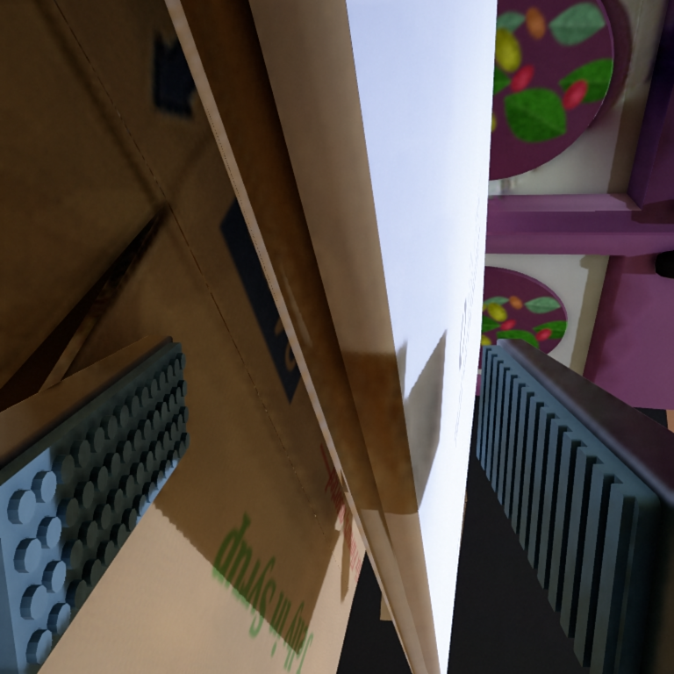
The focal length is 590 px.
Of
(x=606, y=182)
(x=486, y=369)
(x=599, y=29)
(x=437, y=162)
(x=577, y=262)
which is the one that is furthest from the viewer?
(x=577, y=262)

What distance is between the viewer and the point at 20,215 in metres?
0.101

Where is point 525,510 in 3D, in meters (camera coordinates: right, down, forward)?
(0.026, 0.024, 0.082)

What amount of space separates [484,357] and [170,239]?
0.243 feet

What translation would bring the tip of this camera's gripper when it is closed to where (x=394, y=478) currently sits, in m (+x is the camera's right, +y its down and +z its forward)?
(0.009, 0.008, -0.034)

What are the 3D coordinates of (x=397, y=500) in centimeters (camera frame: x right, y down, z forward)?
(0.9, 2.4, 8.7)

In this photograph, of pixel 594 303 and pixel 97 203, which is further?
pixel 594 303

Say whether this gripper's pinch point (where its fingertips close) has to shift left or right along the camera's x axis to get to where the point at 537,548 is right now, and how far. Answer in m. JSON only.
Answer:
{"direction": "right", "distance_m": 0.027}

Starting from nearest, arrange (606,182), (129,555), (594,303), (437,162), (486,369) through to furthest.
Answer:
(437,162)
(486,369)
(129,555)
(606,182)
(594,303)

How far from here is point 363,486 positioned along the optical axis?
0.085 m

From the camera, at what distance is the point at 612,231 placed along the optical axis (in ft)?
2.323

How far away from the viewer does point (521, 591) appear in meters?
1.023

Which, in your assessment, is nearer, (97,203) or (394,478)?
(394,478)

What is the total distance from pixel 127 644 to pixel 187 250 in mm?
93

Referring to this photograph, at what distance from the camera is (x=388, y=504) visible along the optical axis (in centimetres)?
8.8

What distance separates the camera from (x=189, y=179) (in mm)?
138

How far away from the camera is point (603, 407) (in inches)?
2.86

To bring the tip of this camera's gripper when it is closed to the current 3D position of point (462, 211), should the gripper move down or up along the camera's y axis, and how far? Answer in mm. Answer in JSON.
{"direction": "up", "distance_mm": 40}

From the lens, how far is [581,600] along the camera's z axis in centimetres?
6.2

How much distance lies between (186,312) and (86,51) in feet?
0.195

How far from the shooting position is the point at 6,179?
0.320 ft

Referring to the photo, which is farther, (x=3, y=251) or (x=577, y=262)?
(x=577, y=262)

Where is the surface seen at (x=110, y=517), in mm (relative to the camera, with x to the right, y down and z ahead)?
(-29, 23, 76)

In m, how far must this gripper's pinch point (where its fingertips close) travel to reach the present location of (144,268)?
0.049

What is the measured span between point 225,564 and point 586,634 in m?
0.144

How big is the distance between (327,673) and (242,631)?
179mm

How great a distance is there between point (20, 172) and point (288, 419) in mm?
143
